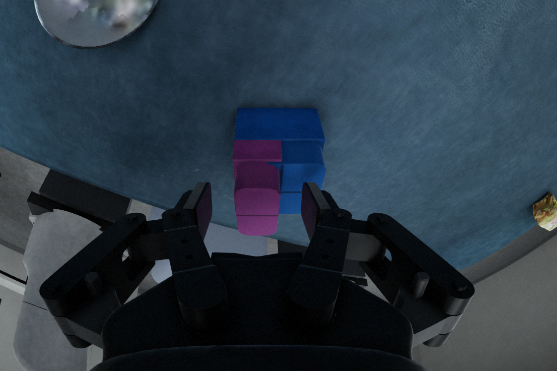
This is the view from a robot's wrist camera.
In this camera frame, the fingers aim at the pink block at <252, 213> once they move down.
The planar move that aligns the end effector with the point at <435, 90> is 14.9 centimeters to the right and 6.9 centimeters up.
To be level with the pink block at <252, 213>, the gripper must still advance 1.5 centimeters.
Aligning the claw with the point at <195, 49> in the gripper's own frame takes 4.1 centimeters to the left and 8.9 centimeters up.
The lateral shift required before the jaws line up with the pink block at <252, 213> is 0.3 centimeters to the left.
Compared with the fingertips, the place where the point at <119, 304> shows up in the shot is lower.
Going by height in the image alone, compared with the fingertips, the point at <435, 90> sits higher.
